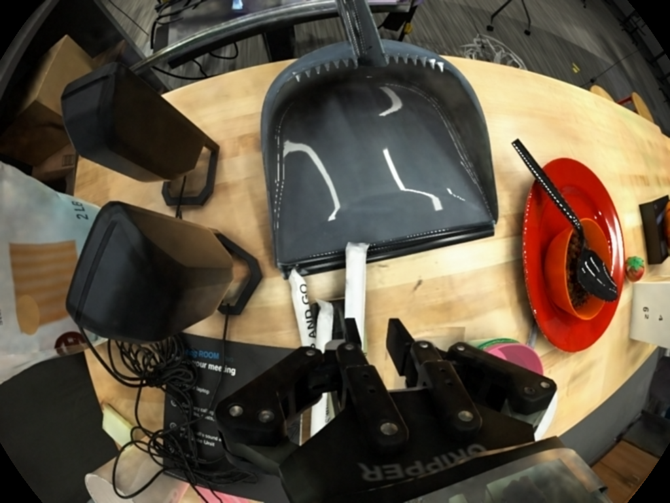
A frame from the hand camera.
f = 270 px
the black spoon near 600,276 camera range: 8 inches
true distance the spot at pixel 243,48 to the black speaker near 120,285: 77 inches
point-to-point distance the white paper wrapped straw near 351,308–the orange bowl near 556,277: 9 inches
